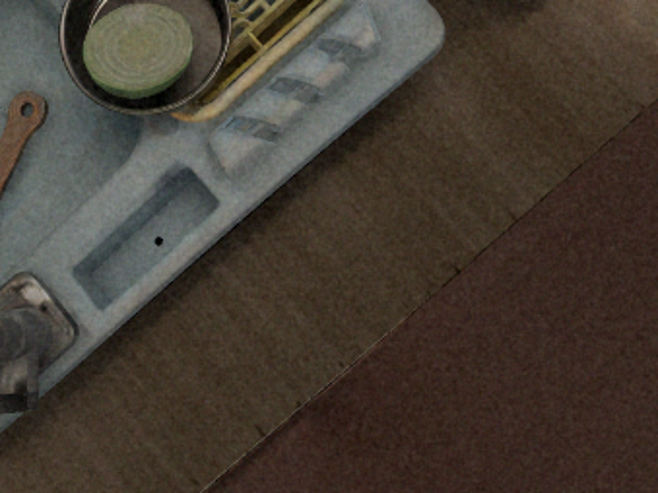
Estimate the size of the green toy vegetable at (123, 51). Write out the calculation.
Real size ≈ 6.0 cm
Edge pixels: (83, 51), (191, 51)
Apparent size = 191 − 83 = 108 px
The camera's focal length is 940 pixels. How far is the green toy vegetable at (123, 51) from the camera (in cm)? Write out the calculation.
Distance from the camera = focal length × real size ÷ apparent size = 940 × 6.0 ÷ 108 = 52.2 cm
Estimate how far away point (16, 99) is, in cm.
63.1
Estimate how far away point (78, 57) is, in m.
0.56
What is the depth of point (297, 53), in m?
0.55
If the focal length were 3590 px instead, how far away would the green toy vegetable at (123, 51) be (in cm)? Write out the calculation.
Distance from the camera = focal length × real size ÷ apparent size = 3590 × 6.0 ÷ 108 = 199.4 cm
